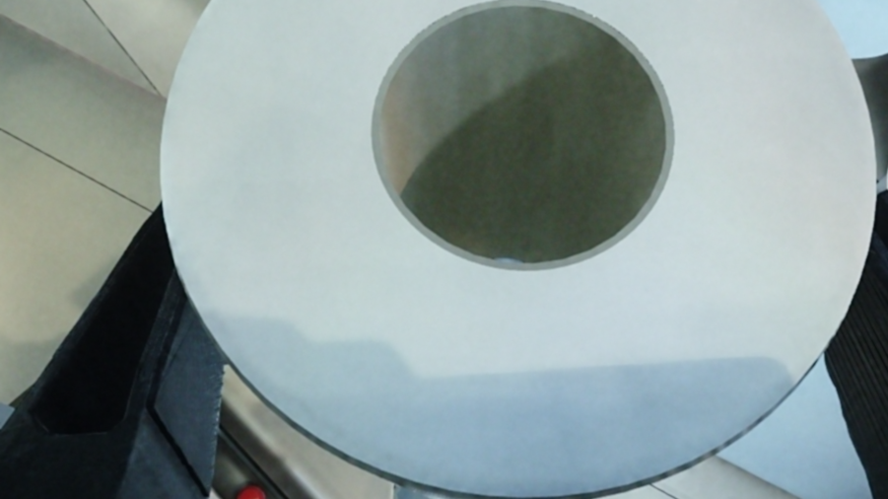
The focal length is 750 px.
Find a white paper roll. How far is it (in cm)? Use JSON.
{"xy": [320, 250], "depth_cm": 8.8}
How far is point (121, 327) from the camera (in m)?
0.10
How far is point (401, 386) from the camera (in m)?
0.08
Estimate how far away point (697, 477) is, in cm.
113.6
